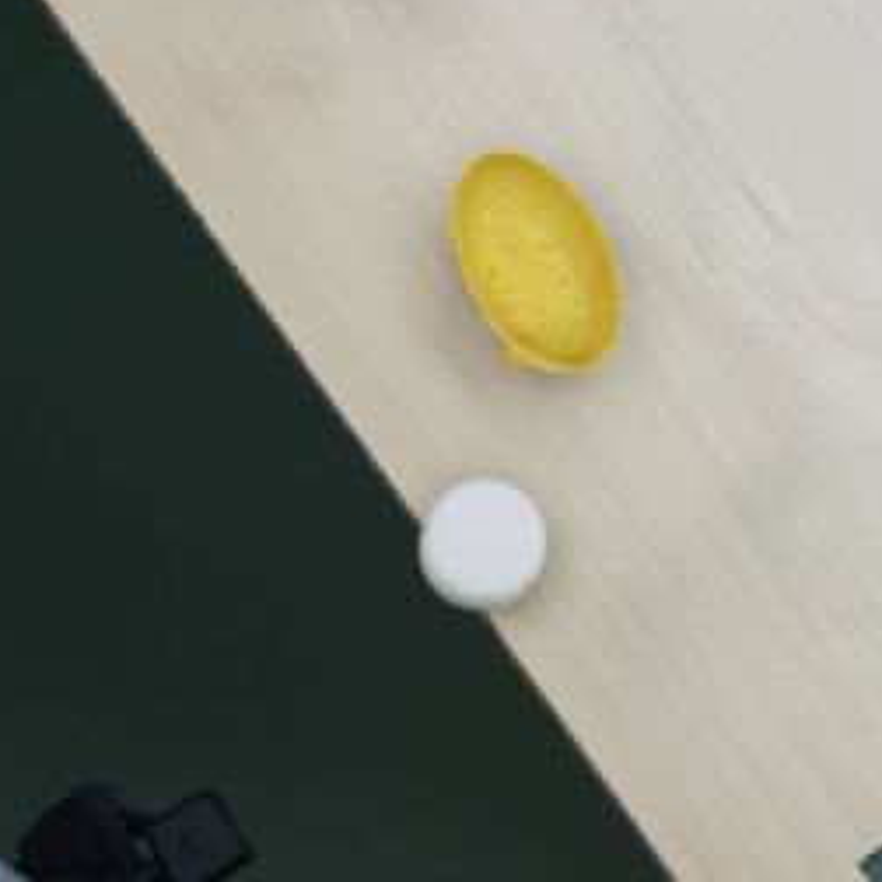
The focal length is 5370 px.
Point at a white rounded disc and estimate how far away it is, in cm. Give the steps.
Position in the image: (509, 533)
Edge pixels: (483, 480), (483, 608)
Size in pixels = 608 − 480 = 128 px
Actual size ≈ 6.7 cm
Depth = focal length × actual size / size in pixels = 5370 × 6.7 / 128 = 281.1 cm
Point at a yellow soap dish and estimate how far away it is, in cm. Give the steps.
Position in the image: (519, 246)
Edge pixels: (483, 154), (589, 366)
Size in pixels = √((589 − 483)² + (366 − 154)²) = 237 px
Actual size ≈ 12.5 cm
Depth = focal length × actual size / size in pixels = 5370 × 12.5 / 237 = 283.2 cm
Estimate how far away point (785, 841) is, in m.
2.786
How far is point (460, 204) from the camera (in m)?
2.836
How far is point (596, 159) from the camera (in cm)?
288.6
